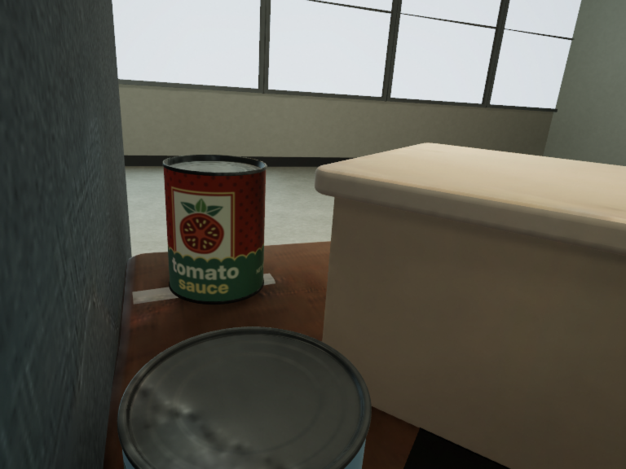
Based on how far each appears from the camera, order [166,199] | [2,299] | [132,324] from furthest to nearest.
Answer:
[166,199] > [132,324] > [2,299]

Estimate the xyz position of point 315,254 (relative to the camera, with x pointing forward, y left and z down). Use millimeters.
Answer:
(349, -2, 16)

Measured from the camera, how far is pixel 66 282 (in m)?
0.107

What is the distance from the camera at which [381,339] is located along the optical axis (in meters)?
0.171

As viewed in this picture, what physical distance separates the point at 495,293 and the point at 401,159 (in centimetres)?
8.1

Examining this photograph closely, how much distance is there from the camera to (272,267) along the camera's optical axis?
12.52 inches

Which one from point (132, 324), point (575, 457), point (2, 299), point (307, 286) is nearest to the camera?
point (2, 299)

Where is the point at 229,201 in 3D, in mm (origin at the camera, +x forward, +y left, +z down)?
(241, 48, -19)

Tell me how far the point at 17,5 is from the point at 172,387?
0.092 meters

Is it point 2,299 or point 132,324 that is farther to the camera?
point 132,324

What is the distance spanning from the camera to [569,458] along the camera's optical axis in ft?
0.471

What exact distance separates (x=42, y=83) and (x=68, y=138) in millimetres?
29

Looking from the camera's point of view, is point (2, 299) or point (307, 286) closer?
point (2, 299)

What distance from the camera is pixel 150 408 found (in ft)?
0.347

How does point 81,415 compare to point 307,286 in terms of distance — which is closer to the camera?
point 81,415

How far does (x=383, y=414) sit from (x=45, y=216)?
14.8cm

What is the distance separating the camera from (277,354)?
0.131m

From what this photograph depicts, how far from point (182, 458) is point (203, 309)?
0.539ft

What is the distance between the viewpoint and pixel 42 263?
0.085 meters

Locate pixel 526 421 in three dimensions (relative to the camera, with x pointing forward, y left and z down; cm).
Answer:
(14.8, -7.5, 6.5)

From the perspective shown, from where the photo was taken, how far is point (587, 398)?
0.136 m

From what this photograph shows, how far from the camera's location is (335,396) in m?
0.114

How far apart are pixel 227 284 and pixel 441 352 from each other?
141 mm
